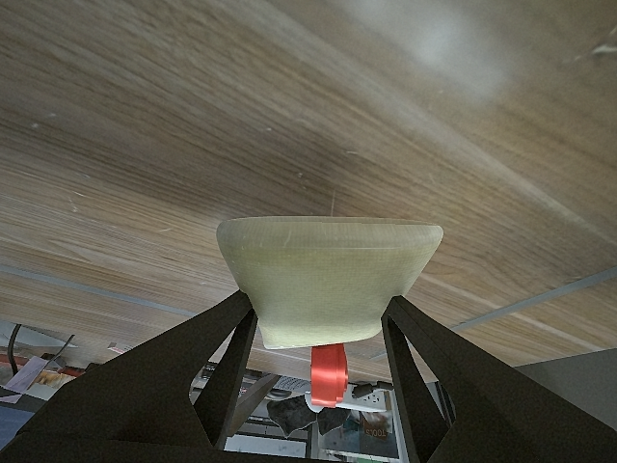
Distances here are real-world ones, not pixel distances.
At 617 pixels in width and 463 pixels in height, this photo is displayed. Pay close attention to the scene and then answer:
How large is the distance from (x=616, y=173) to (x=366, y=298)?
0.18 metres

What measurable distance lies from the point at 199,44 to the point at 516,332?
1.441 feet

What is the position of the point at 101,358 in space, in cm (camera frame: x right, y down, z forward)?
(-71.5, 43.8, 74.7)

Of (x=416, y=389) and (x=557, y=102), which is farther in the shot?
(x=557, y=102)

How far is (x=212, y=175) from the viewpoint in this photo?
151 mm

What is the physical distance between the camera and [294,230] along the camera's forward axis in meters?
0.07

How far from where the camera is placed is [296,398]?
1.43 meters

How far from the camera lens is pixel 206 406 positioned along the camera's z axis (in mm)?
82

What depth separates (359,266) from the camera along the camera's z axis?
0.08 m

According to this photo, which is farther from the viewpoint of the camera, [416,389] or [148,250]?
[148,250]

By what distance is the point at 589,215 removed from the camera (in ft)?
0.50

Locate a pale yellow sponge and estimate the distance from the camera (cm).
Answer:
[332, 295], 9.0 cm

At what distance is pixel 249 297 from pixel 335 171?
0.09 meters

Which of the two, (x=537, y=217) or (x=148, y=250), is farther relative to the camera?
(x=148, y=250)

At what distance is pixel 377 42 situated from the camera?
9.6cm

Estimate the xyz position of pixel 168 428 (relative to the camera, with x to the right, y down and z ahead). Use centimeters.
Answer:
(-3.3, 4.6, 5.0)

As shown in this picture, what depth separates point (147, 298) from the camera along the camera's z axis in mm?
298
